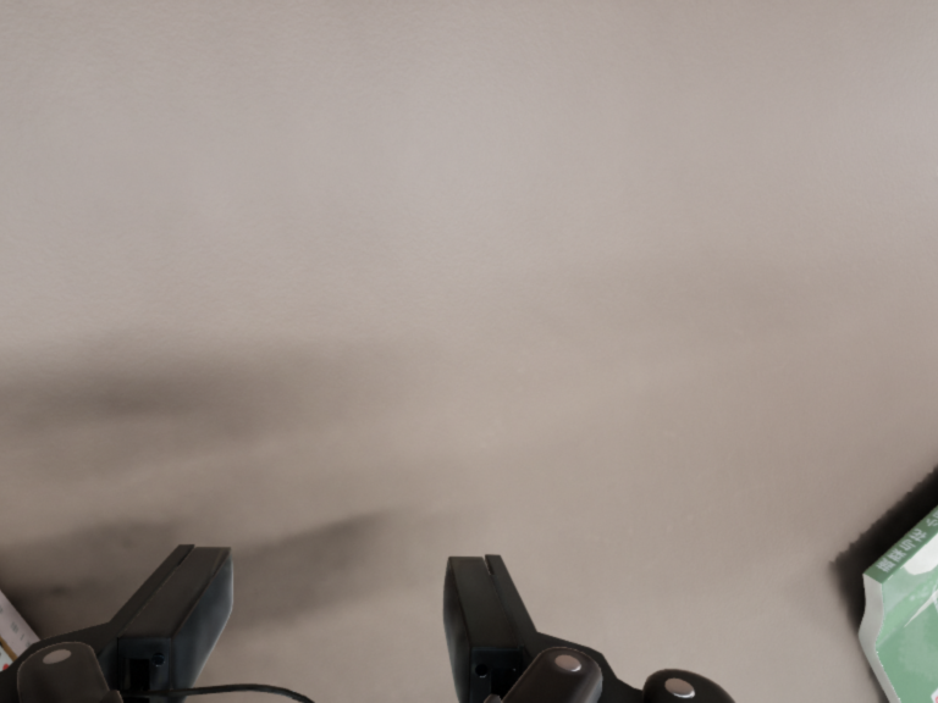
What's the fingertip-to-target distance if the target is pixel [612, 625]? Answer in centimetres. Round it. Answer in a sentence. Right now, pixel [612, 625] is 19cm from the gripper tips.
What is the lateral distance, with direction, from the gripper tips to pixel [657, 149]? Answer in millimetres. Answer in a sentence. Relative to the jaws, the side-to-side position of pixel [657, 149] is 137mm to the right.
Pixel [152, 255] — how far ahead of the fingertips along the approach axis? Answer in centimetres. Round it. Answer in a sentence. Projected onto the approach axis, the distance from the fingertips to pixel [152, 255] comes to 3cm.
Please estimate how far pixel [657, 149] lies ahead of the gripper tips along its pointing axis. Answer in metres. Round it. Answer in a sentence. Ignoring sideways offset, pixel [657, 149] is ahead of the fingertips along the gripper's pointing direction by 0.09m.
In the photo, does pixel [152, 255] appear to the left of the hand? Yep.
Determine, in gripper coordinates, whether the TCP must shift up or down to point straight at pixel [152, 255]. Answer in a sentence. In gripper coordinates, the vertical direction toward pixel [152, 255] is up.
